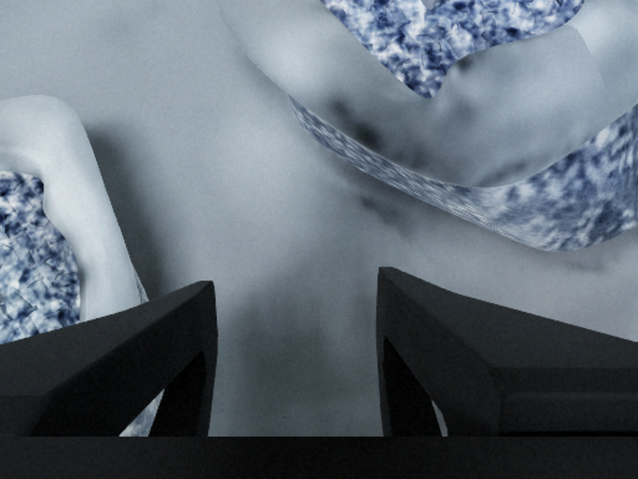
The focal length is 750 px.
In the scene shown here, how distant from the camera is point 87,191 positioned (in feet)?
0.613

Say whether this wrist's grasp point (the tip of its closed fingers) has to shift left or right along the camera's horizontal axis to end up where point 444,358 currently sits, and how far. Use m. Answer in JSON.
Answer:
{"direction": "right", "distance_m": 0.017}

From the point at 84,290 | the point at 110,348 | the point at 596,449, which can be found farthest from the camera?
the point at 84,290

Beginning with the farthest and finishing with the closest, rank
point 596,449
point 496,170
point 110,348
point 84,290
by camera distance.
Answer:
point 496,170 → point 84,290 → point 110,348 → point 596,449

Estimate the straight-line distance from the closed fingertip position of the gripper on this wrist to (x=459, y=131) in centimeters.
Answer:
7.8

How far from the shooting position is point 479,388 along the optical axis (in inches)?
2.49

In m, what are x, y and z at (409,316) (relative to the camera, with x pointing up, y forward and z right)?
(-0.010, 0.096, 0.012)

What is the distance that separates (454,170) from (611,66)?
0.047 meters

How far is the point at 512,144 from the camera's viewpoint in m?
0.192

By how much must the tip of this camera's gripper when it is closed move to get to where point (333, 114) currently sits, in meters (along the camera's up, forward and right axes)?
(0.045, 0.057, 0.008)

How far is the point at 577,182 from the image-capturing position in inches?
8.44

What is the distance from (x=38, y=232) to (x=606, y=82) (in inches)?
6.06

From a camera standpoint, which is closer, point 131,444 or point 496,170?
point 131,444

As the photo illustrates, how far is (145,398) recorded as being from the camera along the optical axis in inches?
3.50

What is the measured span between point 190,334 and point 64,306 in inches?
3.74

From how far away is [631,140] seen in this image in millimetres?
218

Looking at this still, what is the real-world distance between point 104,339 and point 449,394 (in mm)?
38

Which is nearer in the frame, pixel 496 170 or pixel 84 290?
pixel 84 290

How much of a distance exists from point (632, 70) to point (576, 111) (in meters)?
0.018

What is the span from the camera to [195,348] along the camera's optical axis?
0.115 m

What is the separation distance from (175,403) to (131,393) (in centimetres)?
3.9

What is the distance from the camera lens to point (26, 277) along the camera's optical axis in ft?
0.637

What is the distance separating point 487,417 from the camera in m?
0.061

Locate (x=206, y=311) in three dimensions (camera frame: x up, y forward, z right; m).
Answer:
(-0.012, 0.125, -0.019)

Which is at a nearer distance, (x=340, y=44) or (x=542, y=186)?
(x=340, y=44)

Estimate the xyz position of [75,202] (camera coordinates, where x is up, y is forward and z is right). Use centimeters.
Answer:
(0.9, 18.2, -6.0)

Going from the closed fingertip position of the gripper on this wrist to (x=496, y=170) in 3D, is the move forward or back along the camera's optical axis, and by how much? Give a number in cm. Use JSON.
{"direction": "forward", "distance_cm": 5.8}
